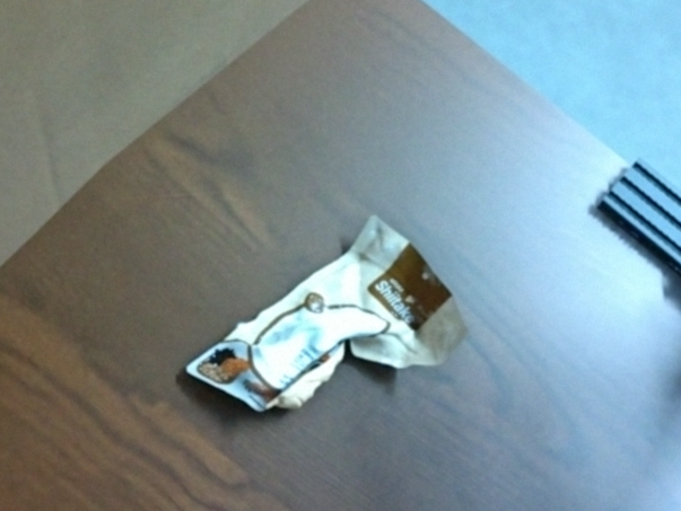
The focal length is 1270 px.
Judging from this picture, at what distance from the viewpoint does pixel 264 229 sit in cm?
111.9

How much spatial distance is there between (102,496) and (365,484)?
21.5cm

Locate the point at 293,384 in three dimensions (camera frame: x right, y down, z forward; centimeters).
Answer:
(-3.8, 10.4, 102.8)

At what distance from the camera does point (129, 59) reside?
98.6 centimetres

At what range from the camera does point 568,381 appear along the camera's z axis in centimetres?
110.9

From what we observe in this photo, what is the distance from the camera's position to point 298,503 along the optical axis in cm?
104.1

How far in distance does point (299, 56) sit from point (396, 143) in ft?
0.41

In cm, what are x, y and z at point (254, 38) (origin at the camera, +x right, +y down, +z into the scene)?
(-7.9, -20.1, 117.2)

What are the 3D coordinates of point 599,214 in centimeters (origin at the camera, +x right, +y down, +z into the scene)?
(23.8, -3.7, 116.9)

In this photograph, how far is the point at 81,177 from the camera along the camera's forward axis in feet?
3.59

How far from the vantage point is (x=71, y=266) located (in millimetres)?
1083

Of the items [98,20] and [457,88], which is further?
[457,88]

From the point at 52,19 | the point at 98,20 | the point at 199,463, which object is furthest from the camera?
the point at 199,463

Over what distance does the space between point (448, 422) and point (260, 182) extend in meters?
0.27

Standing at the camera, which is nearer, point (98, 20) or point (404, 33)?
point (98, 20)

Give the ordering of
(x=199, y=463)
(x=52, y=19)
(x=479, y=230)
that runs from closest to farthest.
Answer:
(x=52, y=19)
(x=199, y=463)
(x=479, y=230)

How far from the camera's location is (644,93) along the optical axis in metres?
2.09

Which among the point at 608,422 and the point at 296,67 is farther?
the point at 296,67

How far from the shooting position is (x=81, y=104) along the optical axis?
0.98m

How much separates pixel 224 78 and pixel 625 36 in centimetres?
113.7

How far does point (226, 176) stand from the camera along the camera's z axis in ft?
3.71

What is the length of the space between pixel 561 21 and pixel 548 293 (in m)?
1.08

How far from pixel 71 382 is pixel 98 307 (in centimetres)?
6.9
